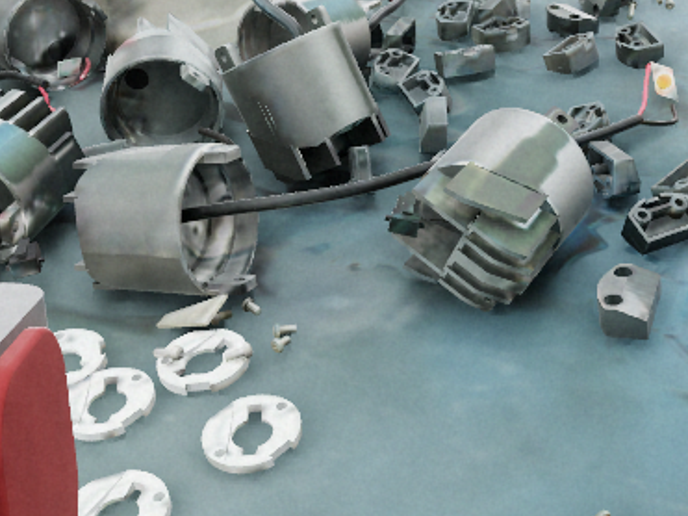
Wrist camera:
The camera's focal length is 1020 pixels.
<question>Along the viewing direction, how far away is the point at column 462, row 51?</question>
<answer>about 421 millimeters</answer>
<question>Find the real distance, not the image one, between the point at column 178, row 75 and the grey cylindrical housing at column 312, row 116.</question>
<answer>about 70 millimeters</answer>
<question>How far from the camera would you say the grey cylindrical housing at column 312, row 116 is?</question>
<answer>about 340 millimeters</answer>
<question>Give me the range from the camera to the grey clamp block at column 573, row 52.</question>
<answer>about 411 millimeters</answer>
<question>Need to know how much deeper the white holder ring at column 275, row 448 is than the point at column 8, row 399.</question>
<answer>about 143 millimeters</answer>
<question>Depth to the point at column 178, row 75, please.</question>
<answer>about 384 millimeters</answer>
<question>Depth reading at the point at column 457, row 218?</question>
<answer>about 278 millimeters</answer>
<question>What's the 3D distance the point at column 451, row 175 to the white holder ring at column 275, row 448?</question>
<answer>about 89 millimeters</answer>
